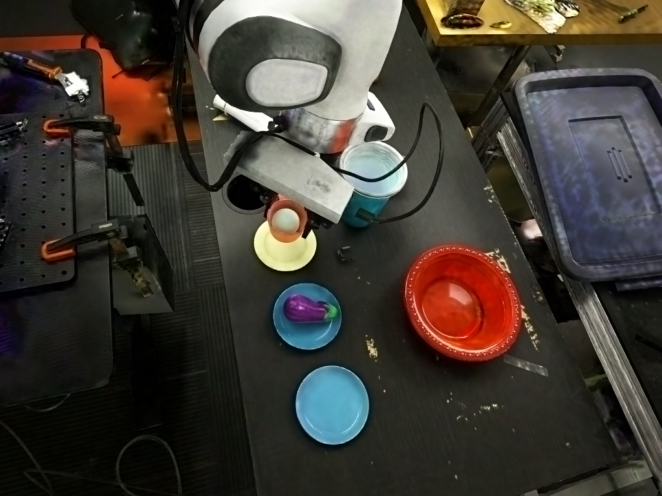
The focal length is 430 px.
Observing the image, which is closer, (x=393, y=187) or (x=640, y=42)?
(x=393, y=187)

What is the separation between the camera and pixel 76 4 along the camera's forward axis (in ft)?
5.84

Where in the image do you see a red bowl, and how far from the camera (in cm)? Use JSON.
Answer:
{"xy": [470, 299], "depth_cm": 67.3}

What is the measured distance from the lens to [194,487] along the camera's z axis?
3.755 feet

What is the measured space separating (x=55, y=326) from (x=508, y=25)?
3.468ft

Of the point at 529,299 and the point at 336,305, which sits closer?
the point at 336,305

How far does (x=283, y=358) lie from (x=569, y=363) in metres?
0.43

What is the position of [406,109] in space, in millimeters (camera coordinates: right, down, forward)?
(150, -274, 841)

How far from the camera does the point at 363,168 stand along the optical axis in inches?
26.51

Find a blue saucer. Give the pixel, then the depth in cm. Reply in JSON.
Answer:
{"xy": [319, 414], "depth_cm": 56.2}

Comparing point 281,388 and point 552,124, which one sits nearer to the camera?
point 281,388

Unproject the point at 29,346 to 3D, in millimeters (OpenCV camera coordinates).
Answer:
(-384, 126, 543)

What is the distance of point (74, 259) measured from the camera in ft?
1.93

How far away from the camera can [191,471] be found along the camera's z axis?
1.16m

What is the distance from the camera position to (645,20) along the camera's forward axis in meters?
1.06

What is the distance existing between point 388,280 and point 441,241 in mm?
123

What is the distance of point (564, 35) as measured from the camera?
99.1 centimetres

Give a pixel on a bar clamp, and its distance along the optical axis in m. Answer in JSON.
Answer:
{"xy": [103, 121], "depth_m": 0.656}

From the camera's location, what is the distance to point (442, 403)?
23.48 inches

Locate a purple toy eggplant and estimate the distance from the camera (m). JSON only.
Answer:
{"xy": [318, 310], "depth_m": 0.593}

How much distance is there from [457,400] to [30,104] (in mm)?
817
